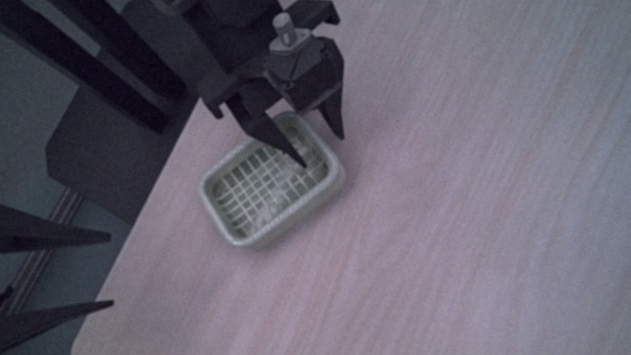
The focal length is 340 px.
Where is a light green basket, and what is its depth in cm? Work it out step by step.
Position in the image: (267, 230)
Edges: (214, 223), (325, 141)
Size in the image = √((325 − 214)² + (223 − 141)²) = 138 px
Real size ≈ 12.0 cm
Depth = focal length × real size ÷ size in the image = 340 × 12.0 ÷ 138 = 29.6 cm
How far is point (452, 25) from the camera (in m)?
0.311
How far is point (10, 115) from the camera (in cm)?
140.2
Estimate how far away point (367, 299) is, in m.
0.283
